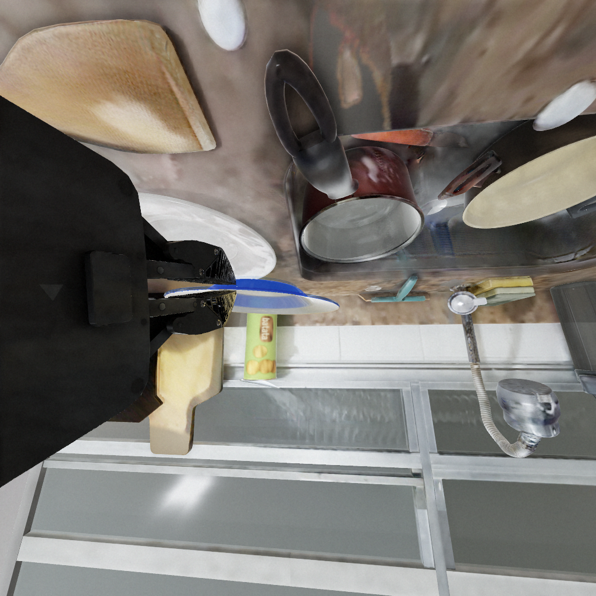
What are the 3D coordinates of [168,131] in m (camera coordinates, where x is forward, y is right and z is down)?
(0.129, -0.085, -0.109)

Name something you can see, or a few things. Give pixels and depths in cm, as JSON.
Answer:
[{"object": "wooden cutting board", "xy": [184, 362], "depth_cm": 49.7}, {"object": "green chips can", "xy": [258, 332], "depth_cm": 45.4}, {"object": "silver tap", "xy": [469, 344], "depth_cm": 43.3}, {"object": "yellow sponge", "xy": [516, 282], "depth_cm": 40.2}, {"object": "saucepan", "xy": [364, 224], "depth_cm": 42.1}]

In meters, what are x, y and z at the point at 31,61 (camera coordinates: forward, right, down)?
(0.095, -0.129, -0.114)

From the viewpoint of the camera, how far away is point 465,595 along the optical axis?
38.1 cm

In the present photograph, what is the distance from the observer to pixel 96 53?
0.308 feet

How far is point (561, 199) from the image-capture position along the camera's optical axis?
0.31 metres

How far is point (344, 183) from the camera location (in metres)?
0.18

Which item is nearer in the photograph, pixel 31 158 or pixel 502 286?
pixel 31 158

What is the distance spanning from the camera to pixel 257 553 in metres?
0.43

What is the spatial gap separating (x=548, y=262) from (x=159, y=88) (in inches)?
25.93

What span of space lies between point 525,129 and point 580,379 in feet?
1.72

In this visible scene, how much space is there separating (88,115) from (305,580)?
76.1cm

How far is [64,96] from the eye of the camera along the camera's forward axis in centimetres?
10.9

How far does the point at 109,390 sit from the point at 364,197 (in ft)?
0.90

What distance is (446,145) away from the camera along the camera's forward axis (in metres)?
0.27

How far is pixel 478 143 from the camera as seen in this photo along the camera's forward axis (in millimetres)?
277

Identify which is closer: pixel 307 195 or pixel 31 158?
pixel 31 158
